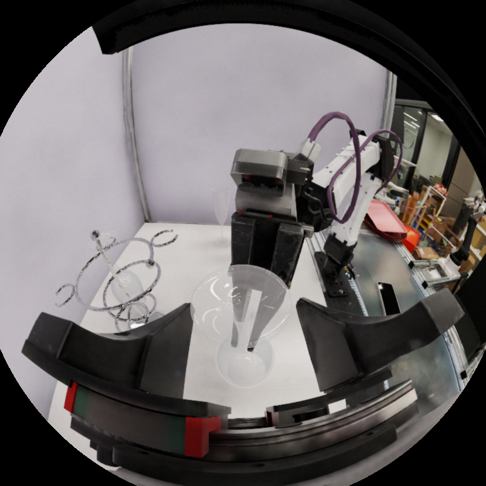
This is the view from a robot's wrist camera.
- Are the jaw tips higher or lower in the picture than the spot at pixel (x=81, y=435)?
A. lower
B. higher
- B
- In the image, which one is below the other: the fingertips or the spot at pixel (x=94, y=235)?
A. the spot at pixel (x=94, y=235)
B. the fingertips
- B
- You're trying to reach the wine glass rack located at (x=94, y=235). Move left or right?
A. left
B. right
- A
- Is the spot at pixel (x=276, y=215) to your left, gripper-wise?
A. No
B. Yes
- A
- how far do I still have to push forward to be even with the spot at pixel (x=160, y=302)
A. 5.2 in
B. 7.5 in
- B
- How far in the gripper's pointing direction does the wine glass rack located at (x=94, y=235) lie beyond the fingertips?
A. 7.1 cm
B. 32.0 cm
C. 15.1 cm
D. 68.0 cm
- A
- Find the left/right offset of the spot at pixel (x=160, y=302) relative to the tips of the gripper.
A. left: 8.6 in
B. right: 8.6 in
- A
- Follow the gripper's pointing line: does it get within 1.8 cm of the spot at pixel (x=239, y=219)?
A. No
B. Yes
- A
